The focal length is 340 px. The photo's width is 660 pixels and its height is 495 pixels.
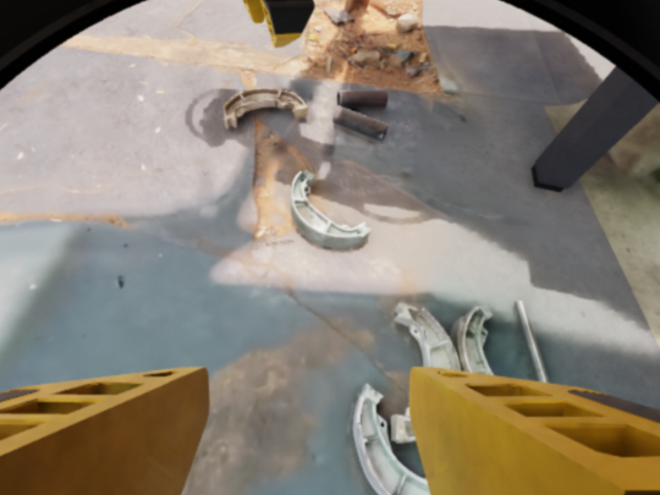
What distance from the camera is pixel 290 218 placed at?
16.67 inches

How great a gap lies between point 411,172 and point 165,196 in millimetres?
333

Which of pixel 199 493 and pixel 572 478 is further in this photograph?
pixel 199 493

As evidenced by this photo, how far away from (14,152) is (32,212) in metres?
0.113

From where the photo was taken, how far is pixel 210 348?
0.336 m

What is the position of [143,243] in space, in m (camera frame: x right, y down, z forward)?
(-0.213, -0.005, 0.384)

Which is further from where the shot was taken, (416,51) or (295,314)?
(416,51)

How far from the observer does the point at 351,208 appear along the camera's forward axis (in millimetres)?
441

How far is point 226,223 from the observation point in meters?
0.410

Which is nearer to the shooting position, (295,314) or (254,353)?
(254,353)

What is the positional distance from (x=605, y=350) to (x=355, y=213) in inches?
12.36

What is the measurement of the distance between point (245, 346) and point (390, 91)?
482 millimetres

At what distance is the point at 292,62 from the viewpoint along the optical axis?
0.595 meters

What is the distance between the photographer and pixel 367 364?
345mm

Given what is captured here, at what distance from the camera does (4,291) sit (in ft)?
1.120

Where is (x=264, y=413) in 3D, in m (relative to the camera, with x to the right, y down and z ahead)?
(-0.059, 0.149, 0.313)

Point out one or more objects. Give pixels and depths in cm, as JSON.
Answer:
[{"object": "dark tube", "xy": [342, 97], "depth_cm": 52.1}, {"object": "grey brake shoe", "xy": [306, 215], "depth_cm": 41.0}, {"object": "brown brake shoe", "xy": [267, 97], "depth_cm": 51.6}]

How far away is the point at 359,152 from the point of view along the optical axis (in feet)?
1.627
